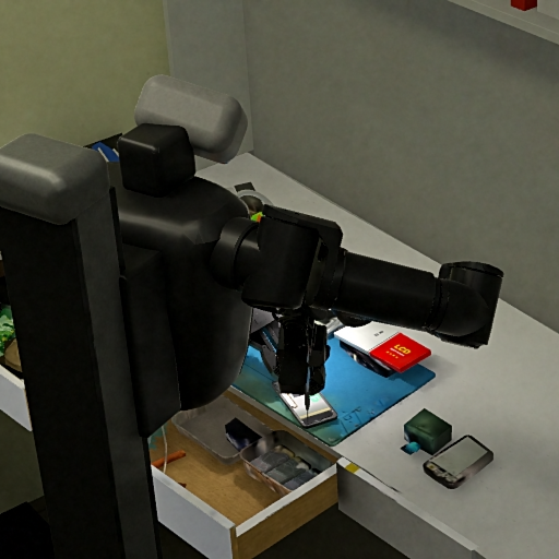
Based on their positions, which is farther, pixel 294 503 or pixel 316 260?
pixel 294 503

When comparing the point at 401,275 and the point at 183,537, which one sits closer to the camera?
the point at 401,275

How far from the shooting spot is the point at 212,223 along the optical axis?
6.984 ft

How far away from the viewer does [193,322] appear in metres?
2.18

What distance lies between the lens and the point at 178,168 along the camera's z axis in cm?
219.1

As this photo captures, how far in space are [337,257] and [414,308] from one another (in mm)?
131

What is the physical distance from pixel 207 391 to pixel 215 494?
1.572 ft

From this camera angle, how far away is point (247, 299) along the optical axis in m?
2.11

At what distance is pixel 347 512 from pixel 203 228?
75.2 centimetres

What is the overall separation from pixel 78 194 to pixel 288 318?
1.856 ft

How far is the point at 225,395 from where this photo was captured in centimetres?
295.6

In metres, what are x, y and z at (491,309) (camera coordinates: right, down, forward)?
(0.309, 0.044, 2.207)

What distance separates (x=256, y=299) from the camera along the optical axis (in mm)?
2095

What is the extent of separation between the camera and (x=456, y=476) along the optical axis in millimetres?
2548

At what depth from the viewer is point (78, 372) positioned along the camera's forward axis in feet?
6.92

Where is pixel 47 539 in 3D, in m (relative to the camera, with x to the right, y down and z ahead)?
(-0.550, 0.617, 3.598)

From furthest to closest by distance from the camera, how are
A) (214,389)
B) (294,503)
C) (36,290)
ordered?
1. (294,503)
2. (214,389)
3. (36,290)
